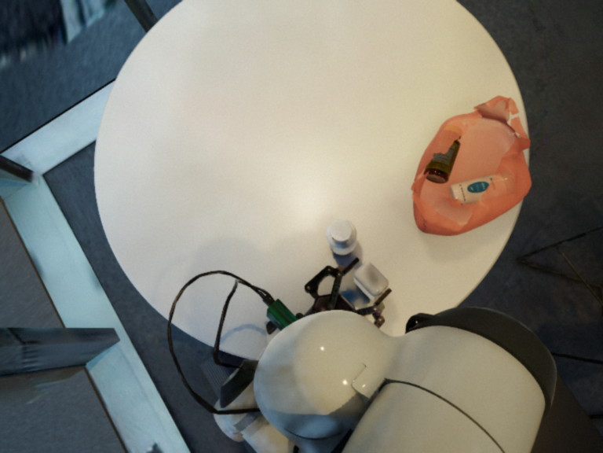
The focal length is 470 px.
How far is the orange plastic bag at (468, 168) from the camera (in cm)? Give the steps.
True size ≈ 19.6 cm
Edges: (446, 120), (492, 220)
Size in the image = √((492 − 446)² + (220 − 120)²) = 110 px
Depth = focal length × true size / size in the image = 470 × 19.6 / 110 = 83.7 cm
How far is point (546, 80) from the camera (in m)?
2.05
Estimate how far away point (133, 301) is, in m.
2.04
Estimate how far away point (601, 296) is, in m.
1.83
